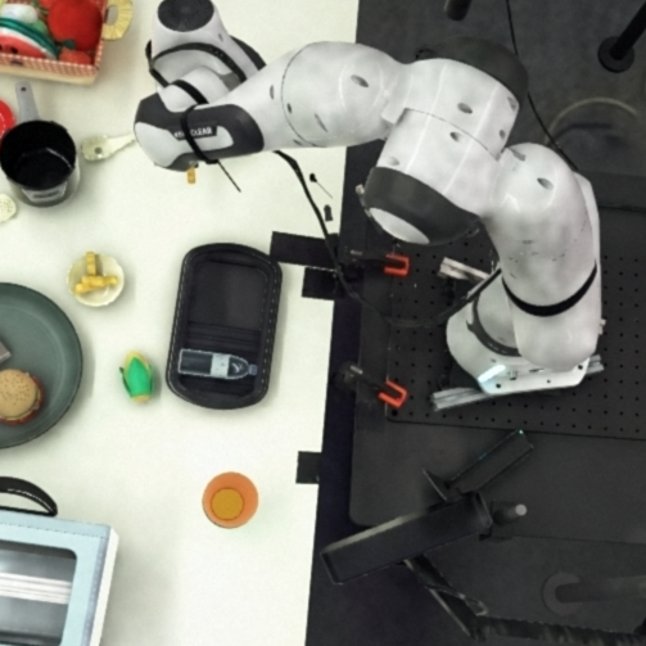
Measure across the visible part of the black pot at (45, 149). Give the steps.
Physical size ≈ 15.2 cm
Edge pixels: (19, 109), (57, 205)
Size in the image = √((57 - 19)² + (205 - 109)²) = 103 px
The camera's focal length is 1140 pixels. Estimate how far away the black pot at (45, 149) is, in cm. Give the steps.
Depth = focal length · physical size / size in the image = 1140 · 15.2 / 103 = 168.2 cm
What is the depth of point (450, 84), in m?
1.116
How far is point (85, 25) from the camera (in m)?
1.723
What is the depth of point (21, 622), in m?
1.512
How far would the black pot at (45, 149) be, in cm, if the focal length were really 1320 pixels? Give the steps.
Depth = focal length · physical size / size in the image = 1320 · 15.2 / 103 = 194.8 cm
